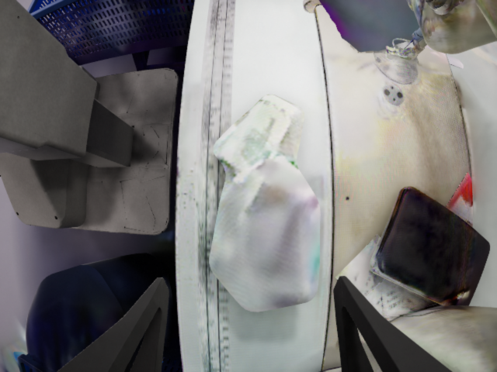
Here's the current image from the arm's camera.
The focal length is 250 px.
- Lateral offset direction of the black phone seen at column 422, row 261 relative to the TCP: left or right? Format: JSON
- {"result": "right"}
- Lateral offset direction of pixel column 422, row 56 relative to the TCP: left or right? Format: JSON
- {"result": "right"}
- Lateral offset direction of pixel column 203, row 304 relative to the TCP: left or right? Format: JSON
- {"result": "left"}
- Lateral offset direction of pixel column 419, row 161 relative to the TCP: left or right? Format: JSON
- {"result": "right"}
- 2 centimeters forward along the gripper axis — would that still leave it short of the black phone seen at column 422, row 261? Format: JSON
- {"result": true}
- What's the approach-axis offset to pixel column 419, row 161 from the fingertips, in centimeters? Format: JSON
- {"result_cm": 10.8}
